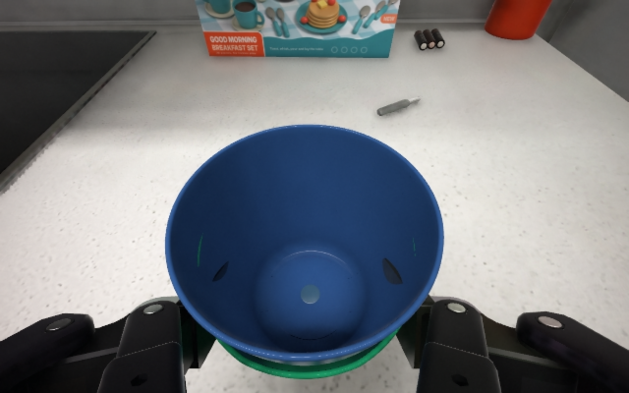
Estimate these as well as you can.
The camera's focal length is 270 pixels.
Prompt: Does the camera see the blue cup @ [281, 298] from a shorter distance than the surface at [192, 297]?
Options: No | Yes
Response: No

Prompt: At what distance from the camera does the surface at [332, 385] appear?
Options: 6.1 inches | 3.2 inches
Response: 6.1 inches

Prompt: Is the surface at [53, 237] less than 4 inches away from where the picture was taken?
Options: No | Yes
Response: No

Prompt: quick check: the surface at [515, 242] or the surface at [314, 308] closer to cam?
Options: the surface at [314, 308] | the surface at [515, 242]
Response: the surface at [314, 308]

